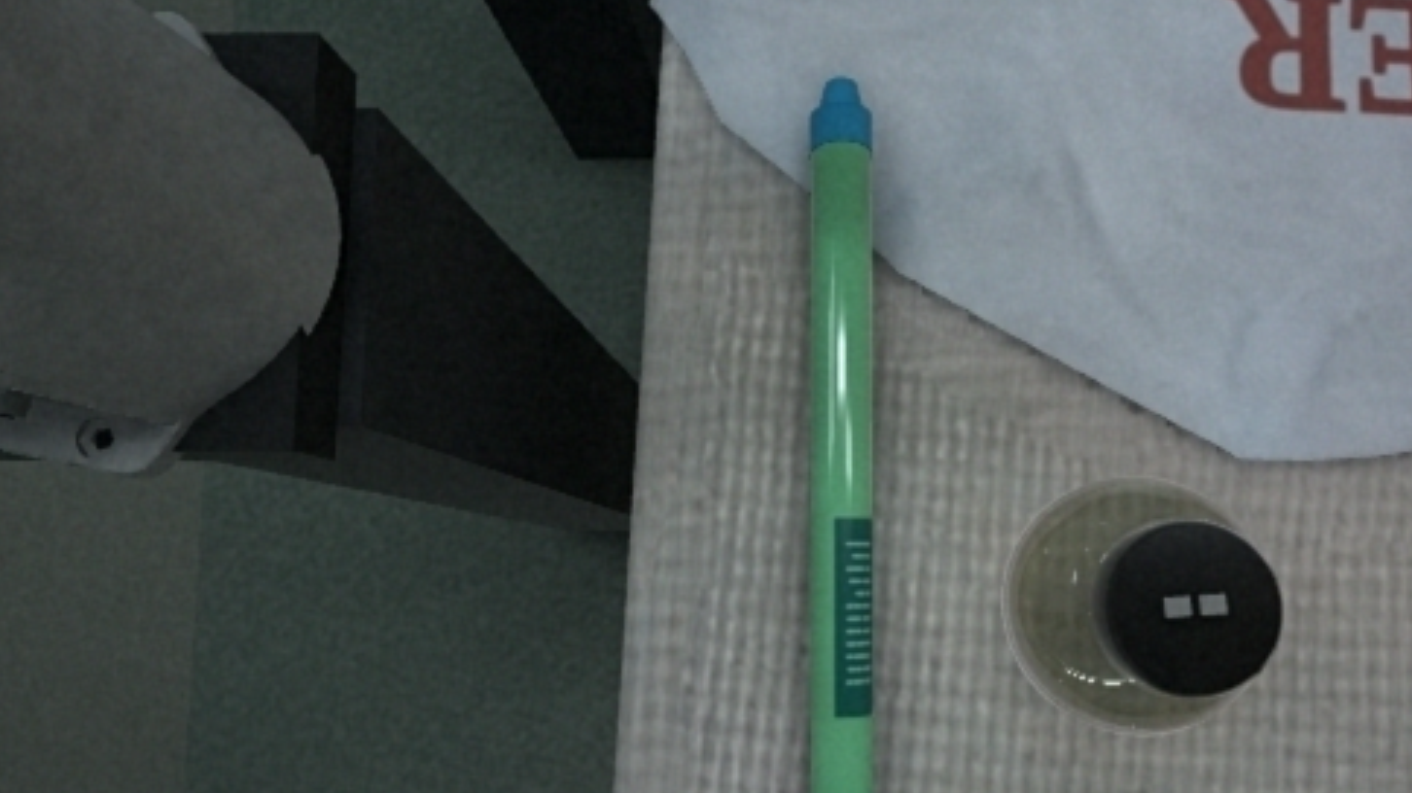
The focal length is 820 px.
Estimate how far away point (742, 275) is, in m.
0.347
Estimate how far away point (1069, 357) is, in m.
0.336
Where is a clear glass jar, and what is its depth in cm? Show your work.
Location: (1147, 555)
Edge pixels: (1041, 510), (1233, 702)
Span in pixels = sqrt((1233 - 1041)^2 + (702 - 510)^2) = 272 px
Physical span: about 9.1 cm
Depth = focal length * physical span / span in pixels = 820 * 9.1 / 272 = 27.4 cm
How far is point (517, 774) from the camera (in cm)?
103.1
